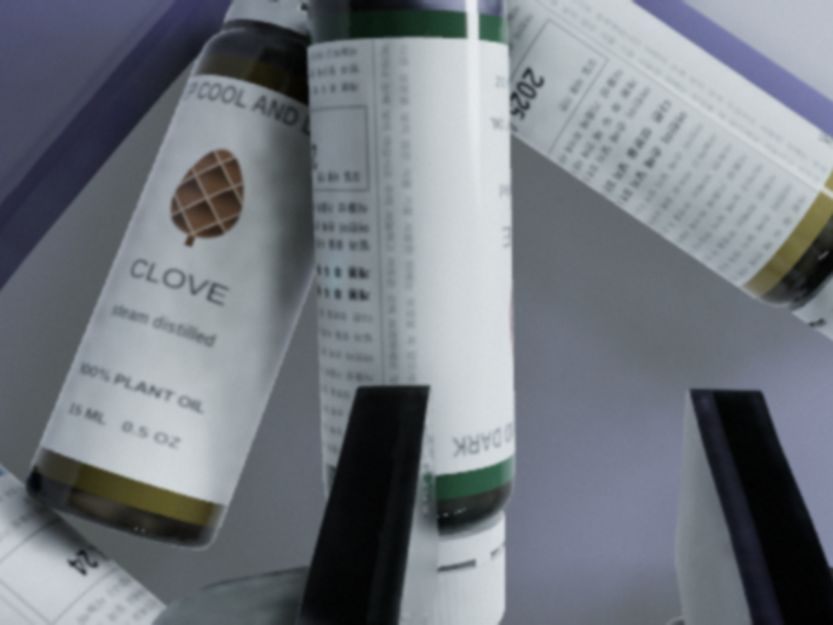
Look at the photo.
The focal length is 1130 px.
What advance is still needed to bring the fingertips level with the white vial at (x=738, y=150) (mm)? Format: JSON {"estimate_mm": 43}
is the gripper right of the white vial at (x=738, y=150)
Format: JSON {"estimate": false}
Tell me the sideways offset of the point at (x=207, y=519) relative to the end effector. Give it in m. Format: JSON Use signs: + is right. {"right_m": -0.042}
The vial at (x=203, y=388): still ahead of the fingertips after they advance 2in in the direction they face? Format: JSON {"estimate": false}
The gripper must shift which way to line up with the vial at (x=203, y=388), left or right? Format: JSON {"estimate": "left"}
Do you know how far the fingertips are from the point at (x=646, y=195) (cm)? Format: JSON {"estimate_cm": 4.8}
